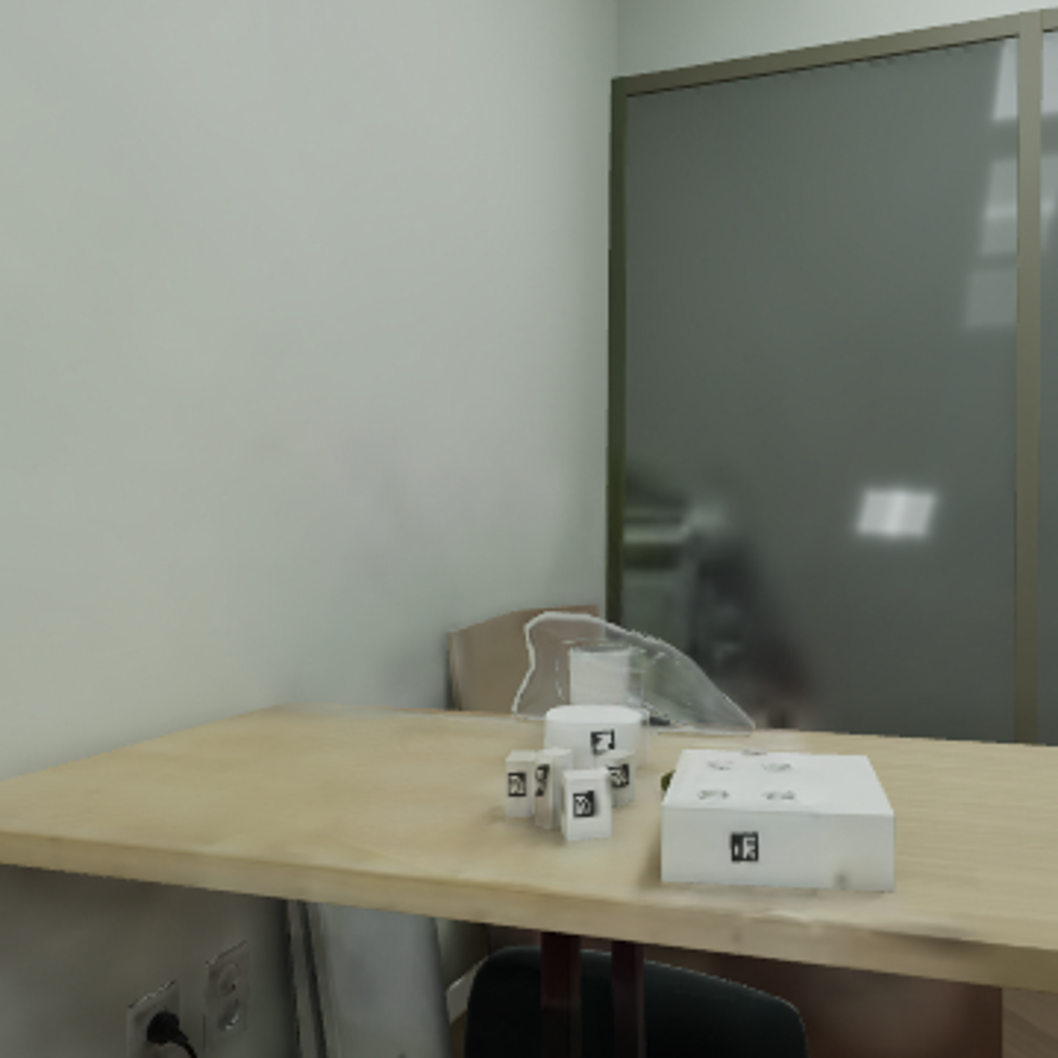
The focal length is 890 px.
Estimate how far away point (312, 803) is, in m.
0.813
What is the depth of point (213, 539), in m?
1.161
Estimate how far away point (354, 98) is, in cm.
141.7
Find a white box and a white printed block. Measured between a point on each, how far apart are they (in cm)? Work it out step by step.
White box: pixel (783, 794), depth ≈ 66.4 cm
White printed block: pixel (551, 774), depth ≈ 74.3 cm
Difference in the image plane ≈ 18.2 cm
Depth difference = 74.3 - 66.4 = 7.9 cm
Distance = √(difference in the image plane² + depth difference²) = √(18.2² + 7.9²) = 19.8 cm
